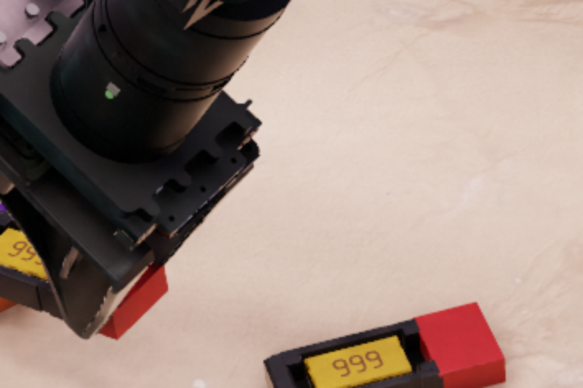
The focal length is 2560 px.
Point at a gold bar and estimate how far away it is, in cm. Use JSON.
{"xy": [318, 372], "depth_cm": 105.3}
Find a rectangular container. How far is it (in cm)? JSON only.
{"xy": [438, 349], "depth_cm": 105.1}
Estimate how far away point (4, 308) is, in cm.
112.6
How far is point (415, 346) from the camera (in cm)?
106.4
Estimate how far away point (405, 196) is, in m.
1.15
